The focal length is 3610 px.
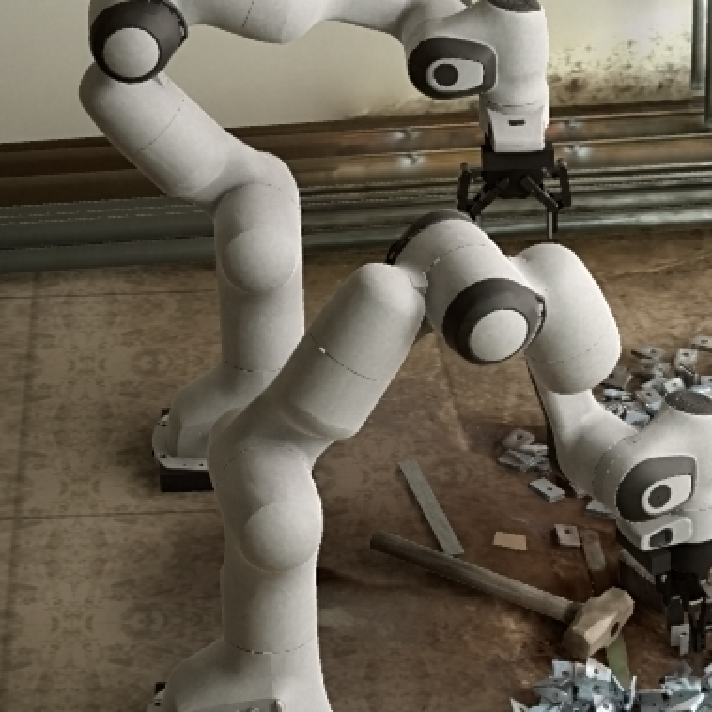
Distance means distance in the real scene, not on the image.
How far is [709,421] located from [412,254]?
465 mm

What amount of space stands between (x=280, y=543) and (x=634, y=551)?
56.0 cm

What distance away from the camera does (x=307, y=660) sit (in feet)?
13.731

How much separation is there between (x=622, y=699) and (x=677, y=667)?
127 mm

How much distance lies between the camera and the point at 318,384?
4.002 m

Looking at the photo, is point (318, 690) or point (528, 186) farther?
point (528, 186)

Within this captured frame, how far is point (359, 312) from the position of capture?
3977 mm

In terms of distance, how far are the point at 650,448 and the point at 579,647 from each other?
31.2cm

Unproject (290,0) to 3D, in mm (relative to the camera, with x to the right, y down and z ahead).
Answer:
(-81, -436, 4455)

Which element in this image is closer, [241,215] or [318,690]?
[318,690]

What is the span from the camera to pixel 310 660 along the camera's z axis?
13.754 ft

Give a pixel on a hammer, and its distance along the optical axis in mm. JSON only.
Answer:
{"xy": [592, 624], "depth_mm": 4434}

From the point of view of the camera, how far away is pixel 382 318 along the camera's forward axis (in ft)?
13.038

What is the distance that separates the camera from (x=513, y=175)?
4.627 m

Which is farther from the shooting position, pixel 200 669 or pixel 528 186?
pixel 528 186

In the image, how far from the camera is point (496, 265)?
157.21 inches

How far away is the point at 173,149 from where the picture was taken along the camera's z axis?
14.903 ft

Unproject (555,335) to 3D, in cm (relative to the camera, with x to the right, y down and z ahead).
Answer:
(22.4, -2.3, 406.5)
